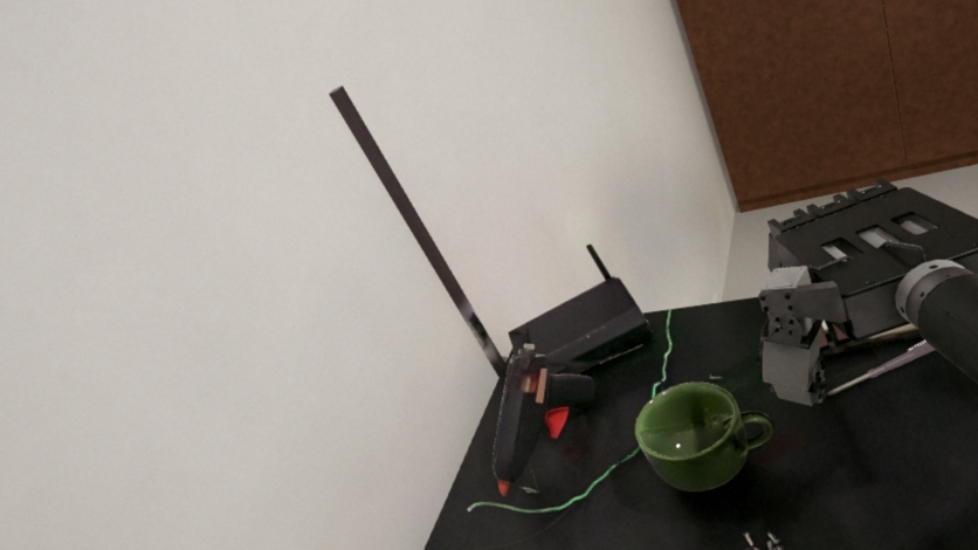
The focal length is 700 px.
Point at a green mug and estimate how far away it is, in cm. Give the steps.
Pixel: (673, 430)
Endpoints: (657, 394), (740, 470)
Size in the image = sqrt((740 - 657)^2 + (470 - 394)^2) = 113 px
Physical size ≈ 10.3 cm
Depth = focal length * physical size / size in the image = 700 * 10.3 / 113 = 63.8 cm
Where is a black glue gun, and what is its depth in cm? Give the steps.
Pixel: (524, 403)
Endpoints: (495, 478), (555, 374)
Size in the image = sqrt((555 - 495)^2 + (478 - 374)^2) = 120 px
Physical size ≈ 13.1 cm
Depth = focal length * physical size / size in the image = 700 * 13.1 / 120 = 76.4 cm
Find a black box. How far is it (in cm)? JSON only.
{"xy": [604, 328], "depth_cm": 88.0}
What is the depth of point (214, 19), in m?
0.65
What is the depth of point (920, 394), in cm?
64.0
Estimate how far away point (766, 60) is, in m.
2.07
